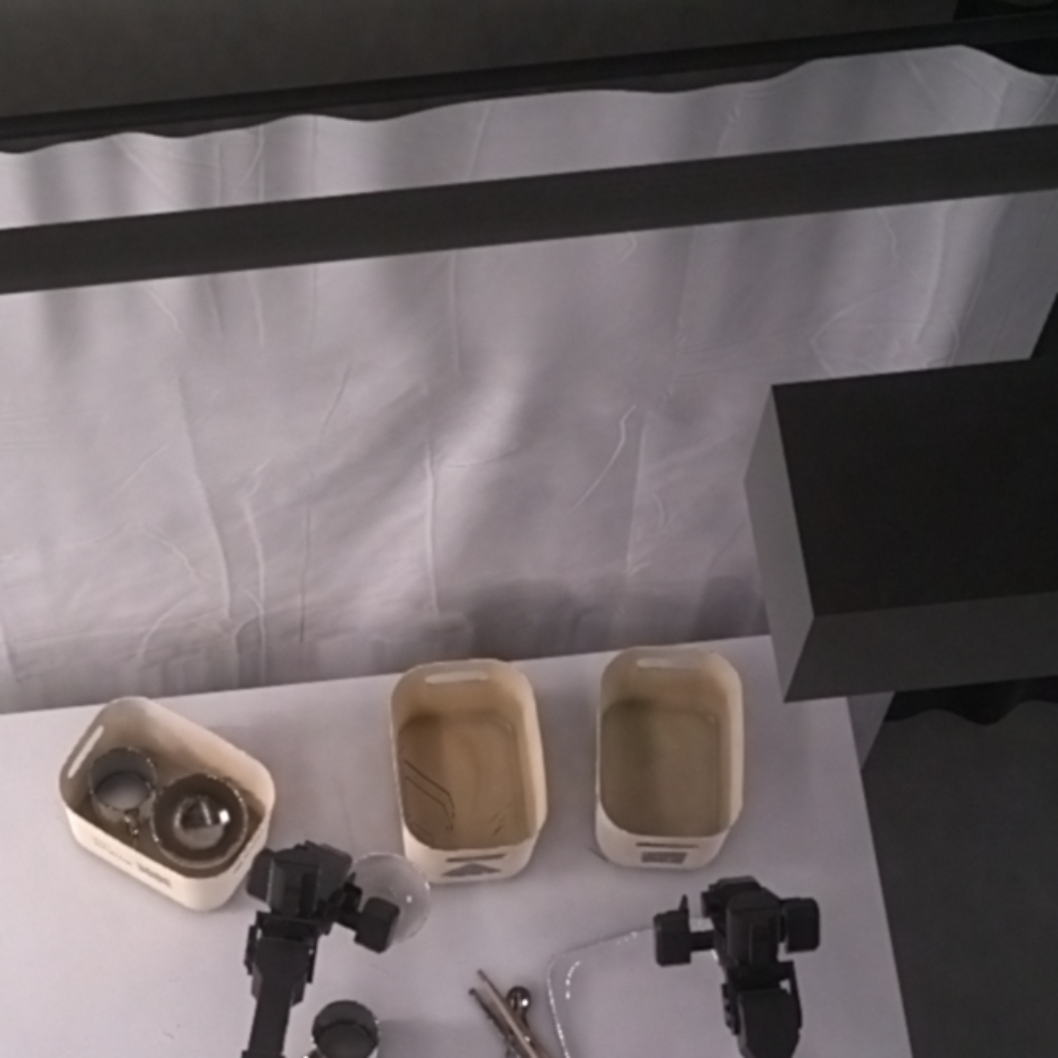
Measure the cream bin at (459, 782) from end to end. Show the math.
True size ≈ 27.2 cm
Edges: (458, 661), (480, 879)
Apparent size = √((480 - 458)² + (879 - 661)²) = 219 px
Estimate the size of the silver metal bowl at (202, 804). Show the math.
True size ≈ 12.2 cm
Edges: (149, 819), (247, 819)
Apparent size = 247 - 149 = 98 px
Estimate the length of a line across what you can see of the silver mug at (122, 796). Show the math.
True size ≈ 10.5 cm
Edges: (122, 747), (122, 829)
Apparent size = 829 - 747 = 82 px
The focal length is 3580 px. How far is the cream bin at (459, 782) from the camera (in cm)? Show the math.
Depth = focal length · true size / apparent size = 3580 · 27.2 / 219 = 444.6 cm
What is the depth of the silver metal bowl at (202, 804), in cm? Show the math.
Depth = focal length · true size / apparent size = 3580 · 12.2 / 98 = 445.7 cm
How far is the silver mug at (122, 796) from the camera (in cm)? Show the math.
Depth = focal length · true size / apparent size = 3580 · 10.5 / 82 = 458.4 cm
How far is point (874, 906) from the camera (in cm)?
444.4
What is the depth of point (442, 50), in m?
3.807
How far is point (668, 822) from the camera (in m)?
4.482
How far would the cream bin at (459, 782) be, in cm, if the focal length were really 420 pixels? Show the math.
Depth = focal length · true size / apparent size = 420 · 27.2 / 219 = 52.2 cm
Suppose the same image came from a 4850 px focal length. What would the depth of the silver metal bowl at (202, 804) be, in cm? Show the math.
Depth = focal length · true size / apparent size = 4850 · 12.2 / 98 = 603.8 cm
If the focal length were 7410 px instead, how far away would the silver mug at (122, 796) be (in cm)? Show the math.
Depth = focal length · true size / apparent size = 7410 · 10.5 / 82 = 948.8 cm
